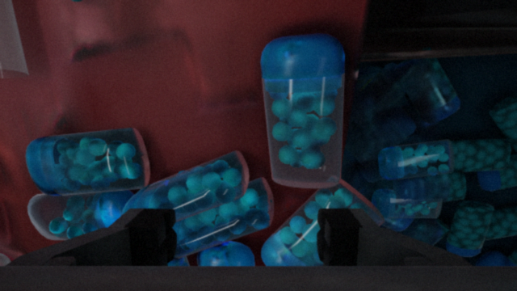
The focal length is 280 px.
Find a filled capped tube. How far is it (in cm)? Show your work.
Location: (297, 146)
Opposite edges: (267, 135), (342, 130)
Size in the image = √((342 - 267)² + (135 - 130)²) = 75 px
True size ≈ 3.5 cm
Distance = focal length × true size / size in the image = 280 × 3.5 / 75 = 13.1 cm
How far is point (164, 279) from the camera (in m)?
0.04
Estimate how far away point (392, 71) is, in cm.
27.6
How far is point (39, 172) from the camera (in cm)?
15.7
